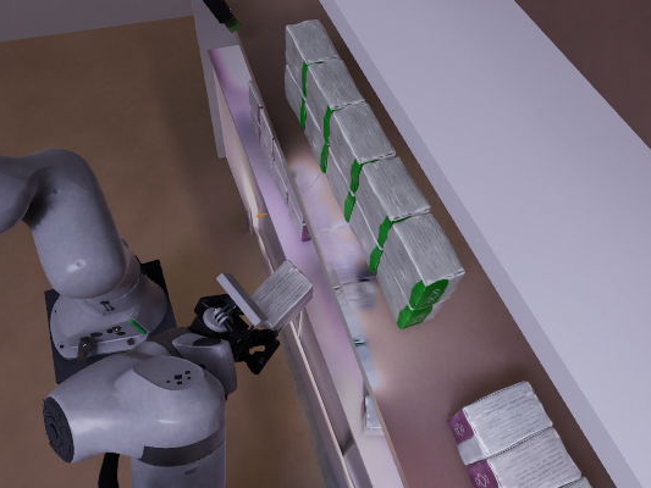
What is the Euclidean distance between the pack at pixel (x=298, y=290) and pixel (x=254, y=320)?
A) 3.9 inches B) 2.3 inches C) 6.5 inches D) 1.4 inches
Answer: C
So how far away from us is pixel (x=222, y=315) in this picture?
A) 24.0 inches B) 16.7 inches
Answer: A
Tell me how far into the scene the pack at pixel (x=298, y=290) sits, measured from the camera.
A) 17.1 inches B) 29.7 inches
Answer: B
